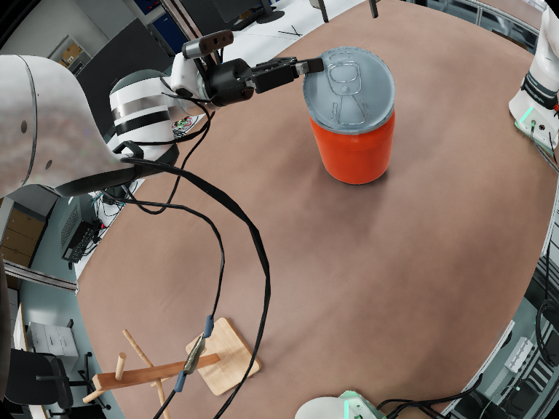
Which of these is closer to the viewer: the large orange can near (367, 121) or the spot at pixel (456, 131)?
A. the spot at pixel (456, 131) B. the large orange can near (367, 121)
B.
The spot at pixel (398, 169): more than 41 inches from the lens or not?
A. No B. Yes
A.
Judging from the image, how far is the spot at pixel (395, 174) from the large orange can near (367, 121)?
A. 17.1 inches B. 32.0 inches C. 9.1 inches D. 60.1 inches
C.
How far does the spot at pixel (387, 170) lie from the point of view of this shot?
A. 9.8 inches B. 21.0 inches
B.
Find which of the spot at pixel (436, 19) and the spot at pixel (373, 253) lies farther from the camera.
A. the spot at pixel (373, 253) B. the spot at pixel (436, 19)
B.
Give me the range from the camera to the spot at pixel (395, 174).
A. 10.6 inches B. 40.2 inches C. 20.6 inches
C.
distance from camera to the spot at pixel (364, 201)?
A. 63.9 inches B. 36.3 inches C. 20.7 inches
C.
How far off is the spot at pixel (387, 170) from the spot at pixel (373, 253)?
A. 4.6 inches B. 1.4 inches C. 8.4 inches D. 2.5 inches
C.
